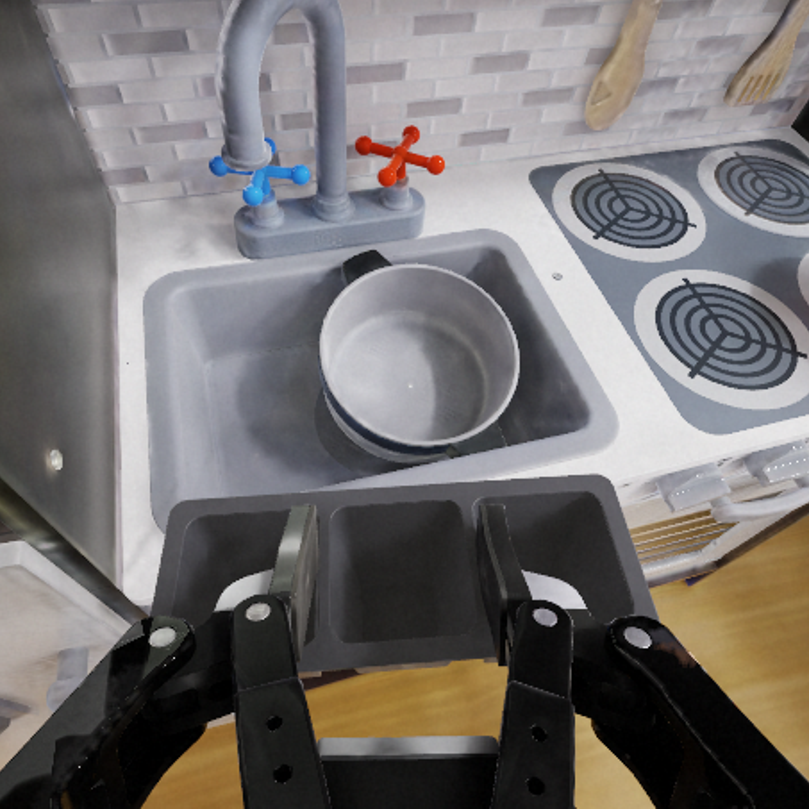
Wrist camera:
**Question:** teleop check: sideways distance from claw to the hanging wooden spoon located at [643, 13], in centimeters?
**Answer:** 16.7 centimeters right.

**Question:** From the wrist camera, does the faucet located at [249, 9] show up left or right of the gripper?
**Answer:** Left.

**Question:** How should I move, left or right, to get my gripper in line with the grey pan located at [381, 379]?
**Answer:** Left.

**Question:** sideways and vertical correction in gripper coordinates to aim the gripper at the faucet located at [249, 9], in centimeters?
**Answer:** 6.3 centimeters left, 15.5 centimeters up.

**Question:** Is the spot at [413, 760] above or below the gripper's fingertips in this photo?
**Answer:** Below.

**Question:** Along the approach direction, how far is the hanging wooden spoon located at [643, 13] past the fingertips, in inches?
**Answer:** 12.6 inches.

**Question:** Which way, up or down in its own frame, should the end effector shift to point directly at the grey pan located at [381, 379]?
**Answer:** Down.

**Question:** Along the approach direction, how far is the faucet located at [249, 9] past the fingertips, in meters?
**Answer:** 0.145 meters.

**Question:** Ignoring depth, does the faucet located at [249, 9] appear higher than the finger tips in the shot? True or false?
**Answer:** True.

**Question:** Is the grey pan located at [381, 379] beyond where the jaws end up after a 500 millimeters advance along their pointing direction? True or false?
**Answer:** False.

